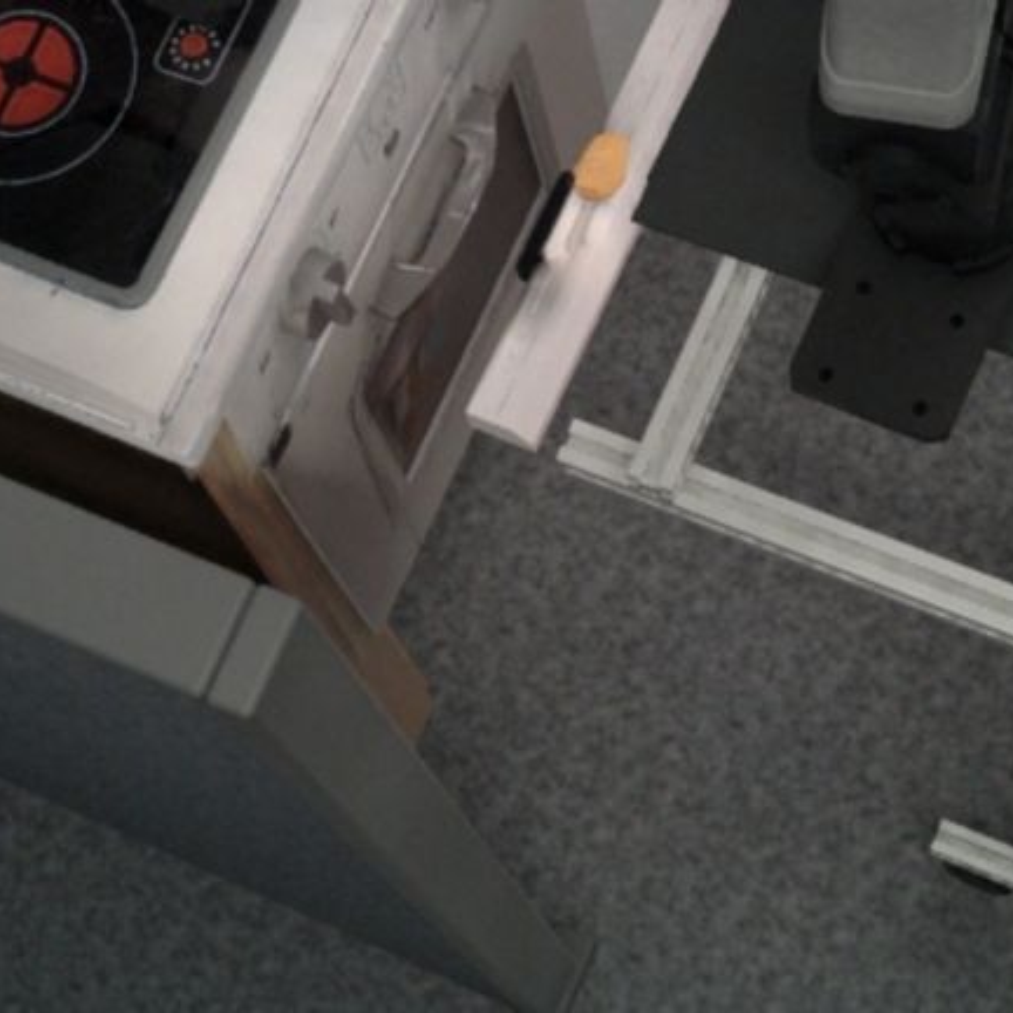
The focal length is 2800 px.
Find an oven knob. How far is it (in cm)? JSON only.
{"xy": [306, 303], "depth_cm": 124.7}
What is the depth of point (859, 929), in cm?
170.9
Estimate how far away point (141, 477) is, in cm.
150.8
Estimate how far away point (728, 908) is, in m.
1.727
